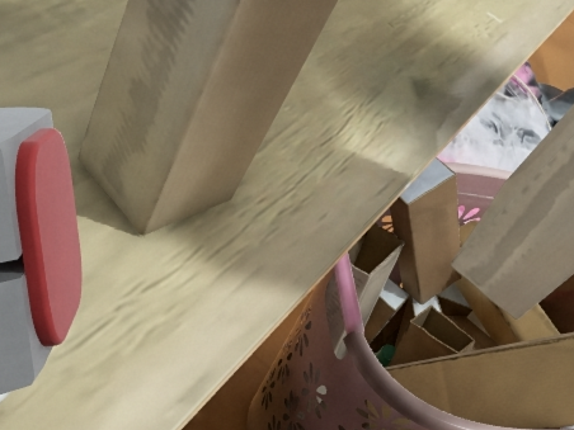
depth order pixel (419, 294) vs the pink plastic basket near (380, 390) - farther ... pixel (419, 294)
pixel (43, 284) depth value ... 121 millimetres
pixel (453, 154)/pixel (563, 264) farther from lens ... pixel (453, 154)
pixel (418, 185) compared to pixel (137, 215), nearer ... pixel (137, 215)
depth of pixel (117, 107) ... 379 millimetres
